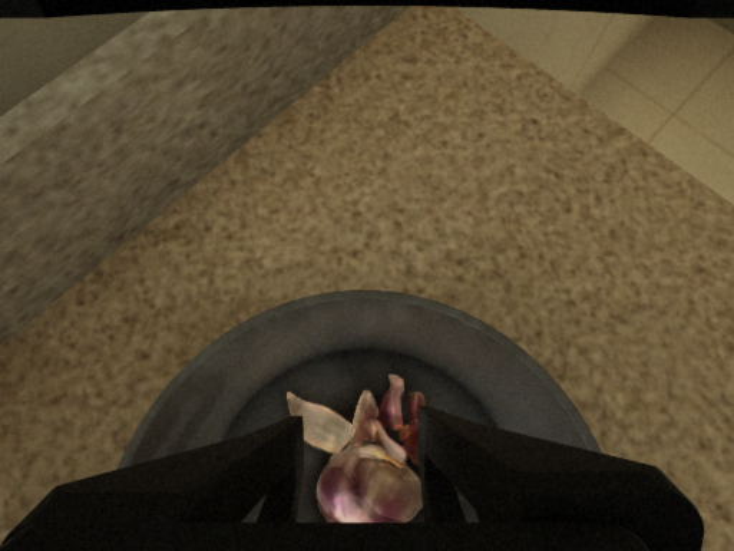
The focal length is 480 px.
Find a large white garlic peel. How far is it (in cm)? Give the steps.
Pixel: (333, 425)
Edges: (289, 411), (351, 442)
Size in pixels = √((351 − 289)² + (442 − 411)²) = 69 px
Real size ≈ 3.5 cm
Distance = focal length × real size ÷ size in pixels = 480 × 3.5 ÷ 69 = 24.3 cm
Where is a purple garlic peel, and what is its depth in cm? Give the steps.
Pixel: (387, 412)
Edges: (391, 455), (400, 377)
Size in pixels = √((400 − 391)² + (455 − 377)²) = 79 px
Real size ≈ 3.8 cm
Distance = focal length × real size ÷ size in pixels = 480 × 3.8 ÷ 79 = 23.1 cm
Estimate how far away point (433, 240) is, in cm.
28.0
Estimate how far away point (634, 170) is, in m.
0.295
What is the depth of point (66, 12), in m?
0.015
